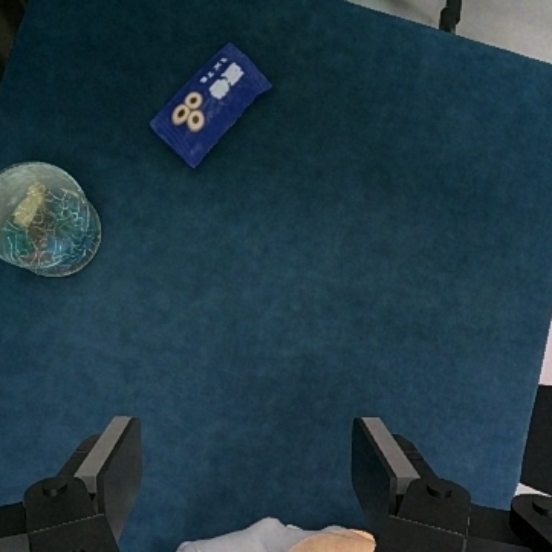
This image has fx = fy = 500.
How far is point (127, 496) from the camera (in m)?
0.133
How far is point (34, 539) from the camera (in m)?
0.080
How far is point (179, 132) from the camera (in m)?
0.497
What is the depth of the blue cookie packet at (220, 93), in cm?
51.7
